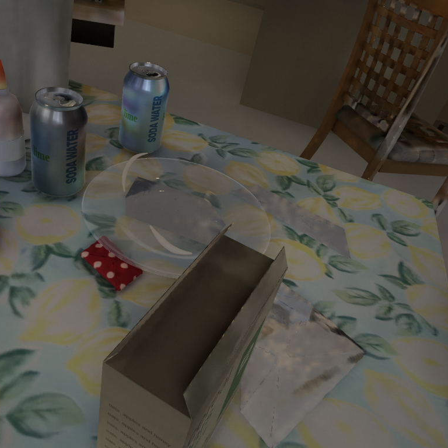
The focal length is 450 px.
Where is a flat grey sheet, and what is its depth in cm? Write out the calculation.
Location: (308, 221)
Endpoints: (247, 187), (347, 244)
Size in the image = sqrt((347 - 247)^2 + (244 - 187)^2) = 115 px
Physical size: about 16.5 cm
Depth = focal length * physical size / size in the image = 450 * 16.5 / 115 = 64.6 cm
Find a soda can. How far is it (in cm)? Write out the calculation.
Location: (60, 161)
Endpoints: (58, 87), (58, 197)
Size in the image = 197 - 87 = 110 px
Physical size: about 13.1 cm
Depth = focal length * physical size / size in the image = 450 * 13.1 / 110 = 53.6 cm
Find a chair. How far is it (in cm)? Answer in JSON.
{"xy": [367, 129], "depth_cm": 167.6}
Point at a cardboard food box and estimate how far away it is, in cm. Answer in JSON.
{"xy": [167, 363], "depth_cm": 23.2}
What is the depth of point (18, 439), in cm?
33.5
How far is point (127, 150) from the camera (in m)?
0.688
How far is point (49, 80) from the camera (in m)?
0.632
